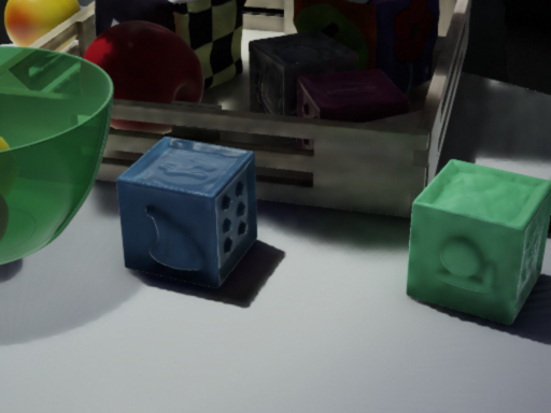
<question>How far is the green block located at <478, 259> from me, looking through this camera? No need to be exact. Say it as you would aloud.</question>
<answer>forty-four centimetres</answer>
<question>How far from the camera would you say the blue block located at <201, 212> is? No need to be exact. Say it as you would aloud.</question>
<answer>forty-six centimetres</answer>
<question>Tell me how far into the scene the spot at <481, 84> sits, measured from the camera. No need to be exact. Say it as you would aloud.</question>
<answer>seventy-two centimetres</answer>
